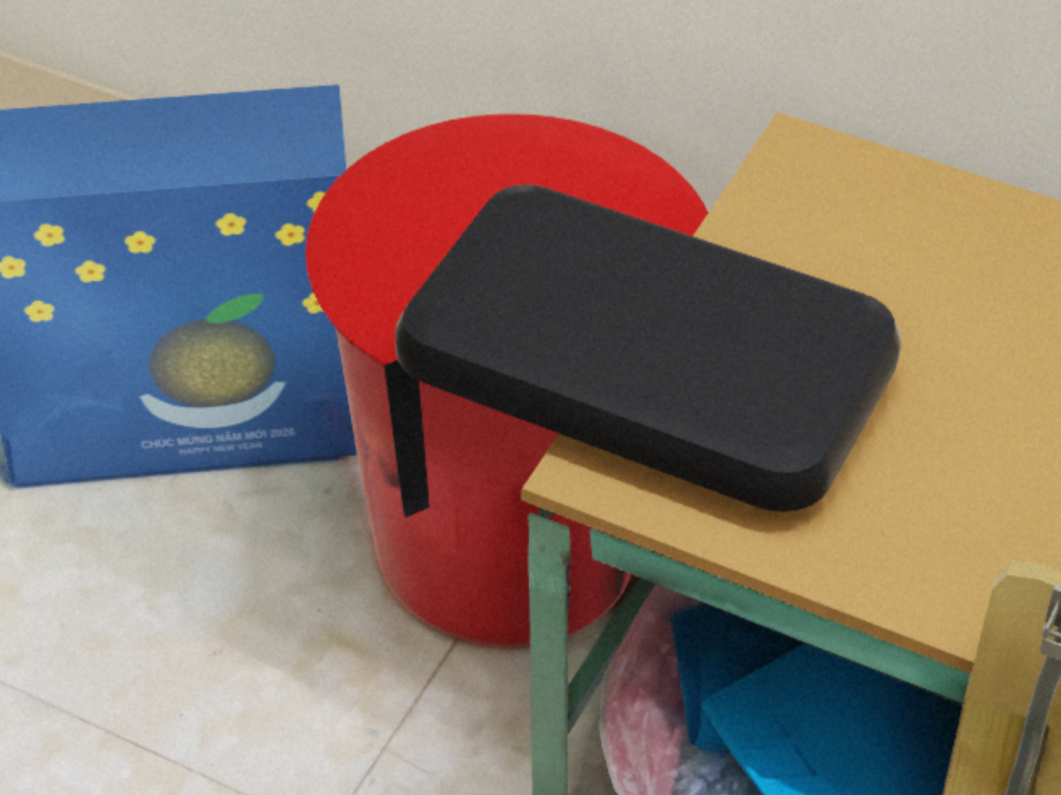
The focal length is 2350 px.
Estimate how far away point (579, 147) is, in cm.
234.2
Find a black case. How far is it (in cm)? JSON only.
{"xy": [600, 311], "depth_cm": 198.6}
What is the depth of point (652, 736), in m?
2.130
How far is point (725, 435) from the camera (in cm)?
188.5
